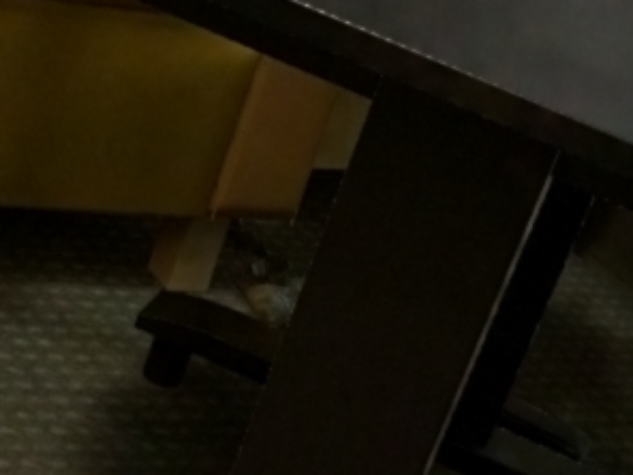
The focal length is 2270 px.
- How far does the camera sit from the point at 1,71?
- That's 2.10 metres.
- How far is the point at 18,52 from me, looking through this camera?
- Maybe 2.10 metres.
- Along the viewing direction, how far away is the point at 58,54?
- Looks like 2.12 metres.
- Does the point at 283,369 appear deeper in the image than the point at 221,133? Reply YES or NO.
- NO
- Find the depth of the point at 125,274.
- I'd say 2.36 metres.
- Please compute the straight-line distance between the point at 127,31 and the point at 283,369.
- They're about 1.17 metres apart.
- What is the true 3D distance from the point at 125,274 to the point at 1,71?
- The distance is about 0.34 metres.
